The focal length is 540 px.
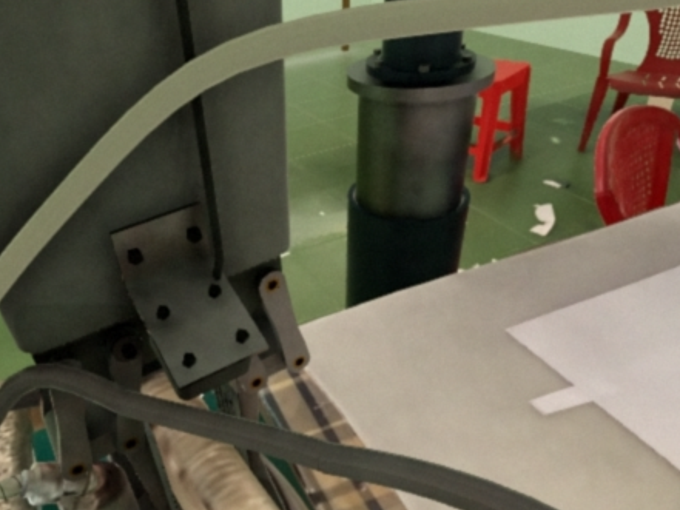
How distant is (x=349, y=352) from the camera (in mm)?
447

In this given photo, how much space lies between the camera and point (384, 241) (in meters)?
0.710

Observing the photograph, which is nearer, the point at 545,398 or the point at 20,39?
the point at 20,39

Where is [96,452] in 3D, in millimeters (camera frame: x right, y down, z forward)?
(-89, 72, 178)

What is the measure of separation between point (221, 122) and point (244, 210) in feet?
0.094

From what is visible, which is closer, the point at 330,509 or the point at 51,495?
the point at 51,495

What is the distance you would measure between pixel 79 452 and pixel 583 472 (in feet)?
1.024

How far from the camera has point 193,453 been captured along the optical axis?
21.4 cm

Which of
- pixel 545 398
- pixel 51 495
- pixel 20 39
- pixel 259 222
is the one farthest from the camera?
pixel 545 398

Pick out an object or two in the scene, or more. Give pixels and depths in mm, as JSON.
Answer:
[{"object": "red plastic chair", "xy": [611, 210], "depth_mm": 1241}]

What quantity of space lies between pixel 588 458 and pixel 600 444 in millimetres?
16

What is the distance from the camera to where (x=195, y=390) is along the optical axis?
0.143 metres

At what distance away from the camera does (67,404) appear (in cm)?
15.6

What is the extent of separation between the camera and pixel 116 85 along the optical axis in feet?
0.404

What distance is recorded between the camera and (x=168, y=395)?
0.777 ft

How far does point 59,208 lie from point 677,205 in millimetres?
672

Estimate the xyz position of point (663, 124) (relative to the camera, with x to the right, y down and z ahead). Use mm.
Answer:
(731, -300, 1503)

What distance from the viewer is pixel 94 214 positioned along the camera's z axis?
133mm
